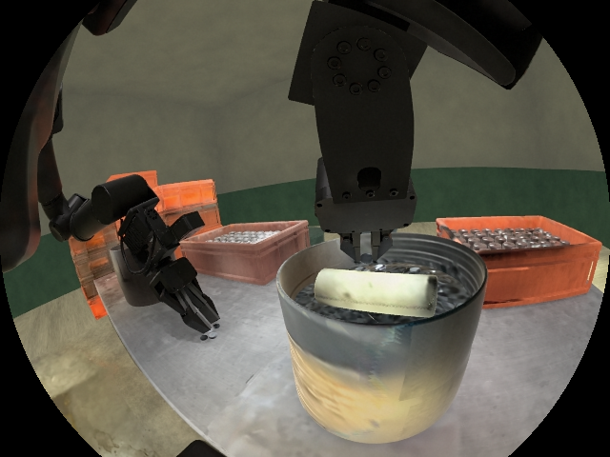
So how far away from us is the cylindrical container at (398,373) in this picture? Answer in inches.
It's 4.2 in away.
How distant is the cylindrical container at (398,373) from the orange crate at (179,194)? Answer in inches.
Somewhere around 36.5 in.
Of the stacked crate at (85,281) and the cream rod at (342,287), which has the smaller depth?
Going with the cream rod.
camera to the orange crate at (179,194) distance pls
Answer in inches.
Its depth is about 30.7 in.
